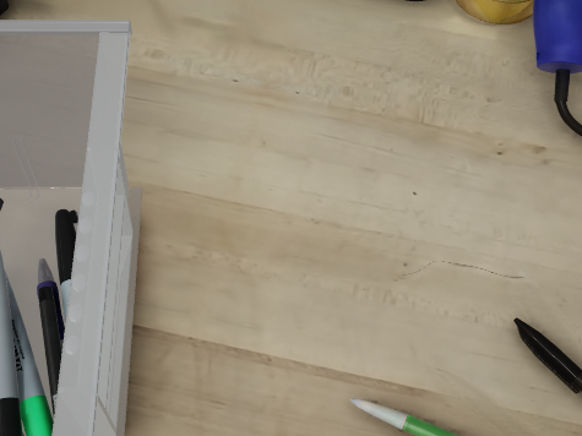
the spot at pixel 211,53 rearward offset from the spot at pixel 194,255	9 cm.
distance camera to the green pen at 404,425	36 cm.
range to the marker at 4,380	34 cm.
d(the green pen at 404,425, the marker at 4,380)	20 cm.
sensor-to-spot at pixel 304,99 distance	48 cm.
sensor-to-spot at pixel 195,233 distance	42 cm.
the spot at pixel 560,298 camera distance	41 cm.
